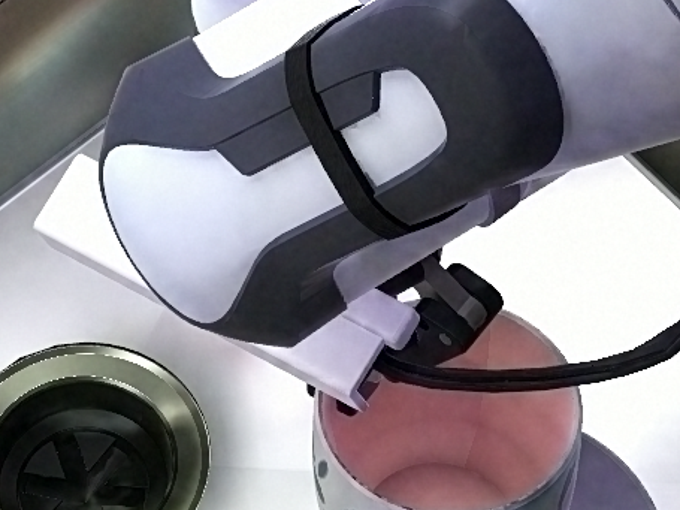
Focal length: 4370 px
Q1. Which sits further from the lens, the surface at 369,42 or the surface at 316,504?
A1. The surface at 316,504.

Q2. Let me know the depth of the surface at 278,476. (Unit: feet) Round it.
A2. Approx. 6 ft.

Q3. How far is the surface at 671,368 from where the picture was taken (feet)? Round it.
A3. Approx. 6 ft.

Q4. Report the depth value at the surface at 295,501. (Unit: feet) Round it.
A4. Approx. 6 ft.

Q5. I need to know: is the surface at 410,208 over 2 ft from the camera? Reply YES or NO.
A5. YES.

